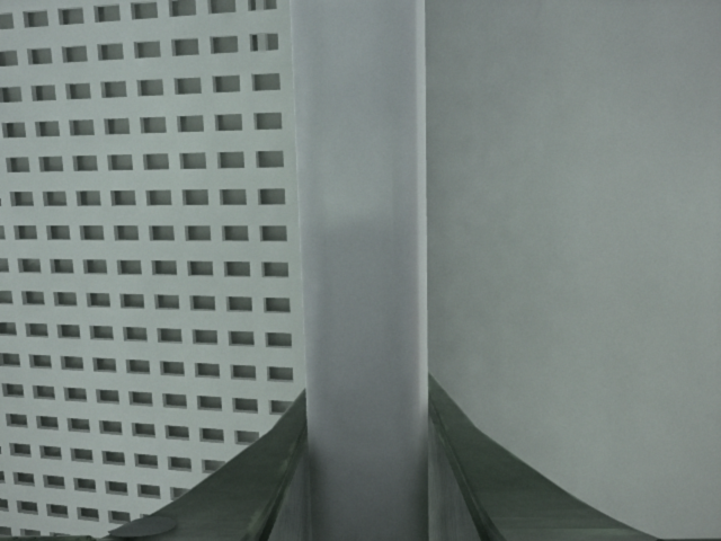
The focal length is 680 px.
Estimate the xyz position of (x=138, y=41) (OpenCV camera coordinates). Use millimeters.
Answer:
(-68, -70, 207)

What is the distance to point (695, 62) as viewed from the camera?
17.9 centimetres

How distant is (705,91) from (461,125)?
6.5 centimetres

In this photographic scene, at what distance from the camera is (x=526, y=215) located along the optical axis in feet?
0.642

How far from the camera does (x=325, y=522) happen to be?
10.2 cm

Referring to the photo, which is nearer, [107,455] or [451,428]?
[451,428]

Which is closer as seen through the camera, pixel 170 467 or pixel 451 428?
pixel 451 428

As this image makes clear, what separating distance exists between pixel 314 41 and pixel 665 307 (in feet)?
0.472

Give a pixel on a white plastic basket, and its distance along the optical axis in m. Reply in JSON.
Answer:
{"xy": [363, 175], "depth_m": 0.091}

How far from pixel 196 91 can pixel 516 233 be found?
4.23 inches

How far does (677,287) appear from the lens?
190mm

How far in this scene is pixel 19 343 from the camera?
0.236 m

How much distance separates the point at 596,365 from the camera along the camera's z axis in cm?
19.9

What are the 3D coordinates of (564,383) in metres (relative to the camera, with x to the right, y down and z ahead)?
(0.061, 0.034, 0.202)

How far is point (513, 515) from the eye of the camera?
74mm

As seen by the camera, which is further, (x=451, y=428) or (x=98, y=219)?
(x=98, y=219)

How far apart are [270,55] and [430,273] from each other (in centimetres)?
8.0

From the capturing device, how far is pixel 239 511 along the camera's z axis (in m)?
0.077
